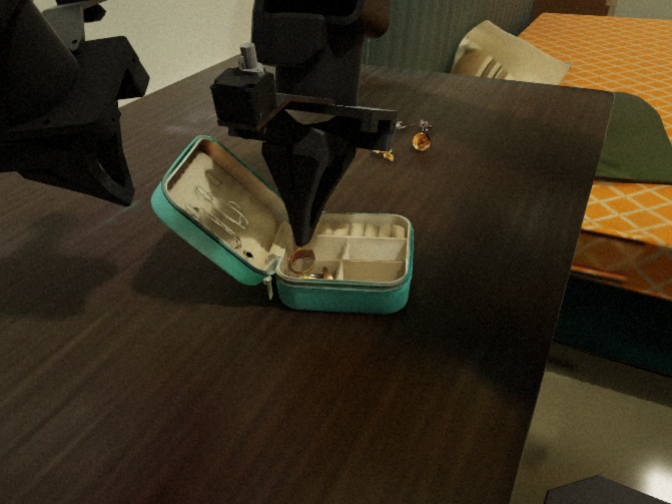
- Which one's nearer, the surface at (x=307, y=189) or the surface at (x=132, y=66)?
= surface at (x=132, y=66)
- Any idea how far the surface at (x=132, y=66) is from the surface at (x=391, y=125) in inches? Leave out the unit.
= 7
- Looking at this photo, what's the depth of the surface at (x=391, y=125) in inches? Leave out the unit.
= 14
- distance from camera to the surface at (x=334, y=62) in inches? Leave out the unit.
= 13
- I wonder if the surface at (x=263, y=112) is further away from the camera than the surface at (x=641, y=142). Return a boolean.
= False
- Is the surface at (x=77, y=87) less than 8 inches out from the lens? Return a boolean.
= False
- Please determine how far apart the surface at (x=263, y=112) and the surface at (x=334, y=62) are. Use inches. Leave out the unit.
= 3
